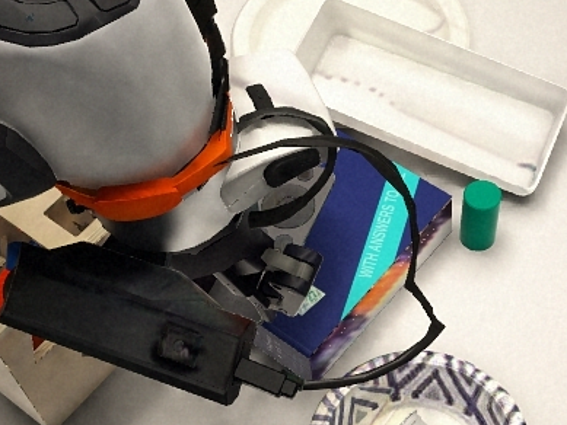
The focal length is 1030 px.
Operator: How far apart, point to point, are point 99,414 and the white plastic tray seen at 462,133, in inches?
Robot: 15.1 in.
Operator: How far apart, point to point, are point 544,168 and the green cylinder seen at 481,233, in inches?
Robot: 3.2 in.
Operator: How far apart, point to point, are point 264,105 and point 356,168, in inches?
Robot: 12.9 in.
Operator: How far apart, point to point, are point 5,386 and point 436,297, in inches?
Robot: 13.1 in.
Operator: Point 446,203 is how far from the camera, in inches?
Robot: 31.9 in.
Operator: Compared with point 264,105, is the white plastic tray seen at 462,133 farther from the camera?
Robot: Yes.
Operator: distance camera the green cylinder seen at 481,233
Measure in inches.
Robot: 31.9 in.
